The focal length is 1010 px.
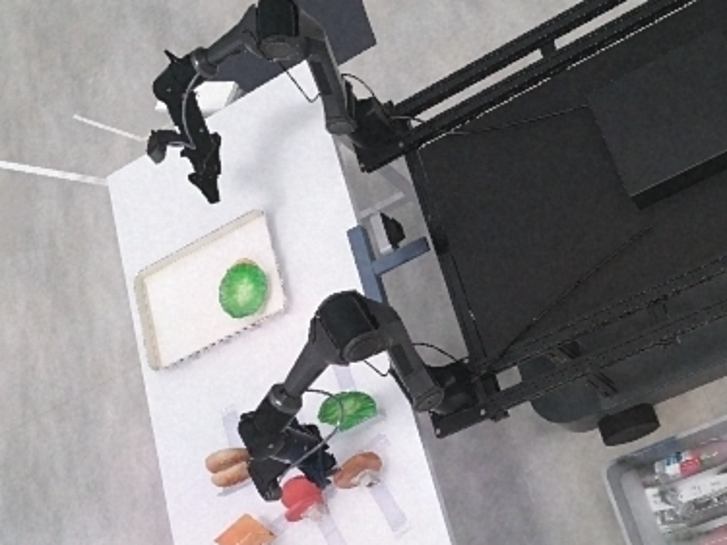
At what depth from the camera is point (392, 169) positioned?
8.553 feet

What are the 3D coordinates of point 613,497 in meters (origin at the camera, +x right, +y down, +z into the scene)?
(0.586, 0.527, 2.307)

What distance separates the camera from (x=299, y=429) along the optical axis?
173.5 centimetres

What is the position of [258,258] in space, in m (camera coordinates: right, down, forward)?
(-0.223, -0.028, 2.171)

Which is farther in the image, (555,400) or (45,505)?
(45,505)

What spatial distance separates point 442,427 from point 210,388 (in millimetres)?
556

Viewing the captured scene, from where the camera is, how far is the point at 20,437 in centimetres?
340.6

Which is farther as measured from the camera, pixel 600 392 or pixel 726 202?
pixel 600 392

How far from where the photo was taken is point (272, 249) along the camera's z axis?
6.987 feet

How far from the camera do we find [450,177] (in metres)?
2.038

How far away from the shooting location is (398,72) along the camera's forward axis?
3095 millimetres

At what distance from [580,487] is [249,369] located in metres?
0.909

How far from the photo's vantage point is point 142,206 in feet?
7.827

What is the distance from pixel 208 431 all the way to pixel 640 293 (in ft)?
3.060

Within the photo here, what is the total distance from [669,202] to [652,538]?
0.925m

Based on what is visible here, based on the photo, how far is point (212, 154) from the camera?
6.668ft

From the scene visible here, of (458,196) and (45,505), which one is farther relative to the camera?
(45,505)
